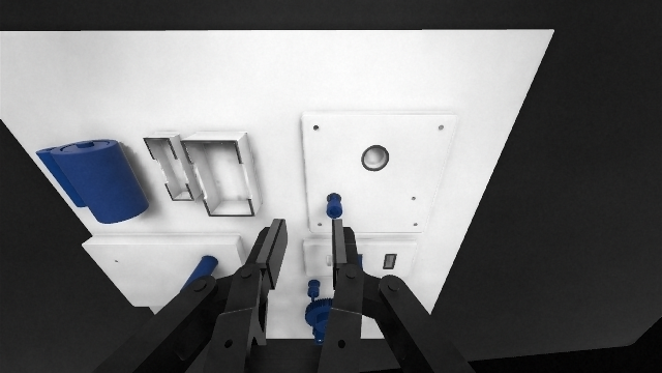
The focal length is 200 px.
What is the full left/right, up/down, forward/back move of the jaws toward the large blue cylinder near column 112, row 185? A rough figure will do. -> left 15 centimeters; up 2 centimeters; forward 3 centimeters
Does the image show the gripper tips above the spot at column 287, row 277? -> yep
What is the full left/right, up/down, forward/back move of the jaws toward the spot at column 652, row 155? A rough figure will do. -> right 29 centimeters; up 3 centimeters; forward 6 centimeters
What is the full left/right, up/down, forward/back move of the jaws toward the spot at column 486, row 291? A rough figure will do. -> right 22 centimeters; down 16 centimeters; forward 6 centimeters
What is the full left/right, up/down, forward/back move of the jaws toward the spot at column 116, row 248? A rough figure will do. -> left 20 centimeters; down 6 centimeters; forward 4 centimeters
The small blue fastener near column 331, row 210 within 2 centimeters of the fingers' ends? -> nope
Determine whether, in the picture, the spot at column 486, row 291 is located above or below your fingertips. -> below
